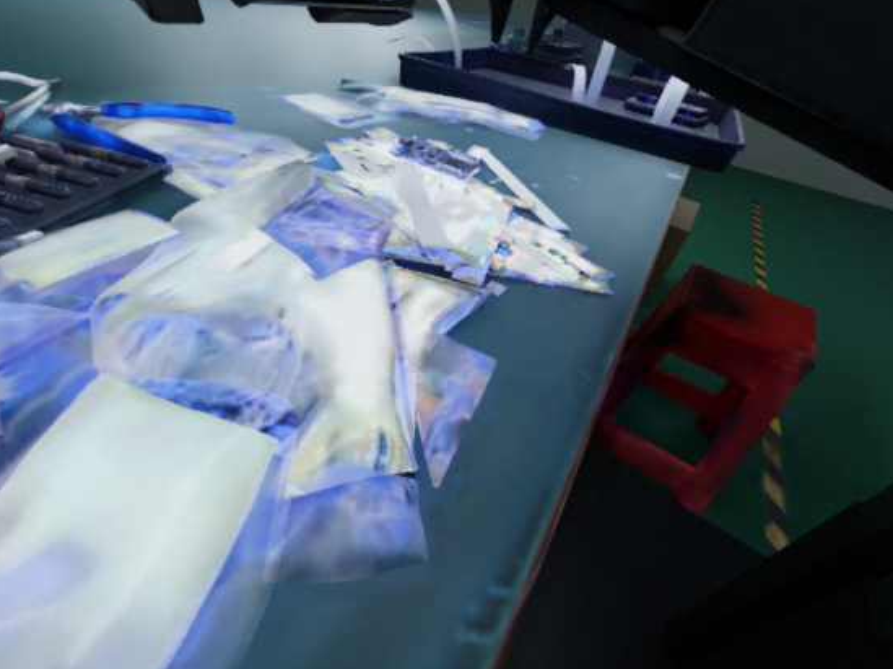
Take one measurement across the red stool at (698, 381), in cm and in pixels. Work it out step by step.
Real size ≈ 51.0 cm
Endpoints: (634, 467), (767, 291)
Apparent size = √((767 − 634)² + (467 − 291)²) = 221 px
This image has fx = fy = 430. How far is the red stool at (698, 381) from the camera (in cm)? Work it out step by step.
Depth = focal length × real size / apparent size = 430 × 51.0 / 221 = 99.2 cm
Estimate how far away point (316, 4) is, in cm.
18.1
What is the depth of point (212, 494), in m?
0.10
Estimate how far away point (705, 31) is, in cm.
10.5
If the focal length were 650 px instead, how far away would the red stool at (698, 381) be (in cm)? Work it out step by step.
Depth = focal length × real size / apparent size = 650 × 51.0 / 221 = 150.0 cm
